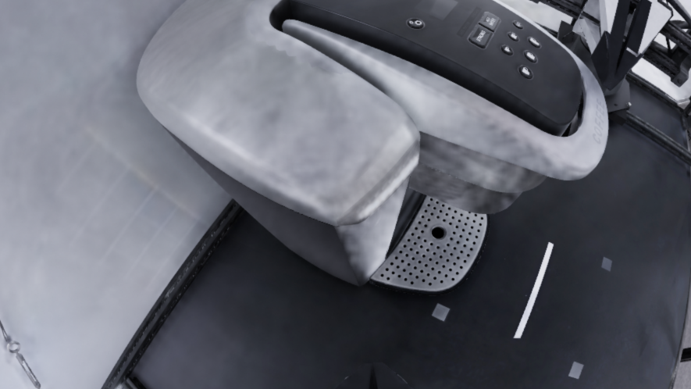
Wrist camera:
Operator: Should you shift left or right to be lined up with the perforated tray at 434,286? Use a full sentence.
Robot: Relative to my fingers, the perforated tray at 434,286 is on my right.
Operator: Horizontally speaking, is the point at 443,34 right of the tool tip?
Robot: Yep.
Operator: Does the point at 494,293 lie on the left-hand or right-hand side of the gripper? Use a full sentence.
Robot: To center on the point at 494,293, the arm must translate right.
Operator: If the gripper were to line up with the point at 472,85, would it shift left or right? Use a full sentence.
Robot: For alignment with the point at 472,85, the direction of travel is right.
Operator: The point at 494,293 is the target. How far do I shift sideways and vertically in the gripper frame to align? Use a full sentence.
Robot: The in-plane displacement from the gripper axis to the point at 494,293 amounts to 16.0 cm to the right and 12.9 cm down.
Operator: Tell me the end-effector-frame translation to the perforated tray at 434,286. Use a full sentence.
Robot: In the end effector's own frame, reaching the perforated tray at 434,286 takes a move of 7.3 cm to the right, 10.0 cm down and 23.4 cm forward.
